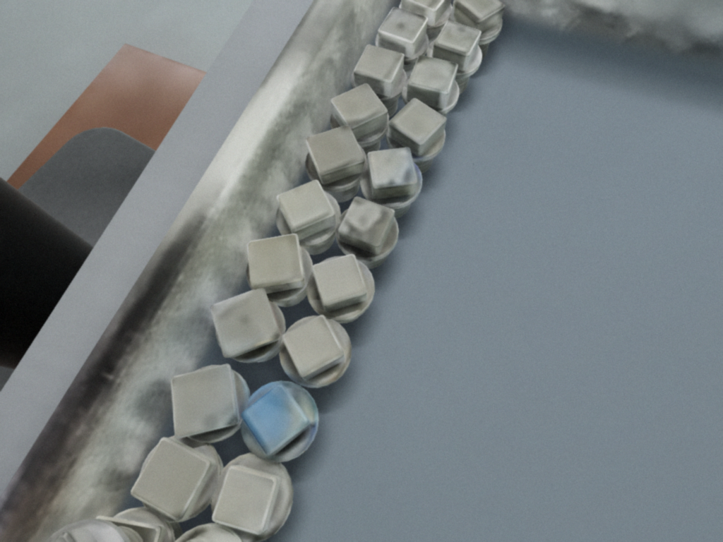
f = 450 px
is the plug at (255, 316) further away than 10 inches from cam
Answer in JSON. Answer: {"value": false}
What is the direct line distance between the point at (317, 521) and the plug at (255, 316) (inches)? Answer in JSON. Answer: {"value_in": 3.0}
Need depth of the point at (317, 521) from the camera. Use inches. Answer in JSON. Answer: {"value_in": 6.4}
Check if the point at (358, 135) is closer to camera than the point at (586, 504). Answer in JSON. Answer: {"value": false}
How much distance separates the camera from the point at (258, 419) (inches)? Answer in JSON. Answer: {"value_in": 5.8}
